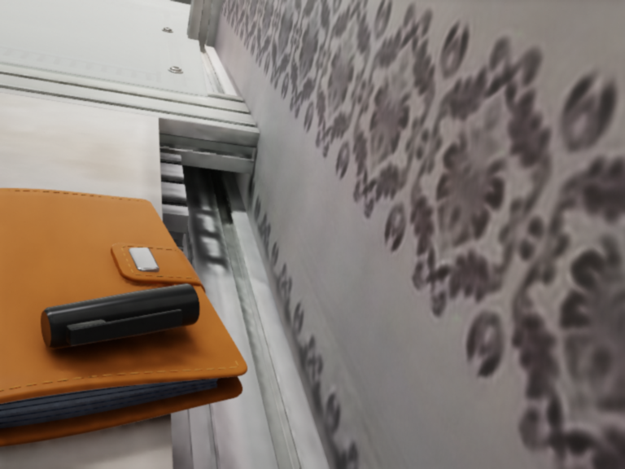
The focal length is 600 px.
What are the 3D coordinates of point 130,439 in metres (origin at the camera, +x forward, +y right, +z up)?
(0.143, -0.043, -0.049)

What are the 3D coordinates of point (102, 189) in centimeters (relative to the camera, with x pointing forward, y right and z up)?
(26.2, -9.2, 2.0)

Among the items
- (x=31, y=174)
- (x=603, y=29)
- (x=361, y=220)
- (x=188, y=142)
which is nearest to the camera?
(x=603, y=29)

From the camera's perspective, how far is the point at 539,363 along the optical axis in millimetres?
122

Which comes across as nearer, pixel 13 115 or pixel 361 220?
pixel 361 220

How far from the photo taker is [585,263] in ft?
0.372

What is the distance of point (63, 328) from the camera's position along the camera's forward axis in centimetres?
13.7

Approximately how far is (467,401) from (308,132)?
0.581 feet

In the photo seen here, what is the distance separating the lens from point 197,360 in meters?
0.154

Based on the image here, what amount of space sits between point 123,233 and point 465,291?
117 mm

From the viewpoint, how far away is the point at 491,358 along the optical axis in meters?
0.137

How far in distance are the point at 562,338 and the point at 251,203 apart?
0.294 m

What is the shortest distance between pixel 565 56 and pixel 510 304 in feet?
0.176

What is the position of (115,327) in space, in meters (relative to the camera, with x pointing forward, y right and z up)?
(0.141, -0.046, -0.022)

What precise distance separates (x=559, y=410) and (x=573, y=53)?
71 mm

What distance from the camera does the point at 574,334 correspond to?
114mm

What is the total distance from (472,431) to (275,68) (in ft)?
0.918

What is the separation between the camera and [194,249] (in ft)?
1.110

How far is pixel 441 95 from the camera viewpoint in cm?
17.2

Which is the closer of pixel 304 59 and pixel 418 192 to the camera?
pixel 418 192

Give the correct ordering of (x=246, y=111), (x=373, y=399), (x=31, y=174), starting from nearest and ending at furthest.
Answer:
(x=373, y=399) → (x=31, y=174) → (x=246, y=111)

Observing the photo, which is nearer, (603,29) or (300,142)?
(603,29)

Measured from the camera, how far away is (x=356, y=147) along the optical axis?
23.0cm
